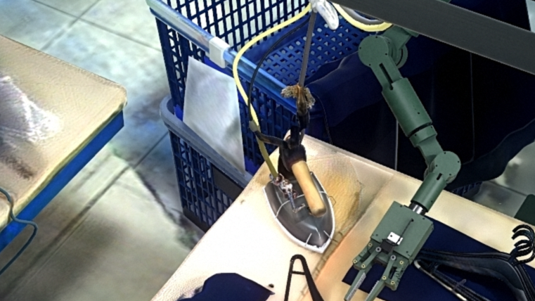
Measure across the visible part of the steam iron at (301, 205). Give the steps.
Physical size ≈ 21.8 cm
Edges: (277, 162), (325, 248)
Size in the image = √((325 - 277)² + (248 - 162)²) = 98 px
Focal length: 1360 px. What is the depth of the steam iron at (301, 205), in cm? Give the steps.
Distance = focal length × physical size / size in the image = 1360 × 21.8 / 98 = 302.5 cm
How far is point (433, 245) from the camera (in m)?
2.932
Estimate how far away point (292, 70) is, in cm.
392.6
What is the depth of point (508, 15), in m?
3.503
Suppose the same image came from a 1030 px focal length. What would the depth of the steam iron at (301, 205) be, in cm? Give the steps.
Distance = focal length × physical size / size in the image = 1030 × 21.8 / 98 = 229.1 cm
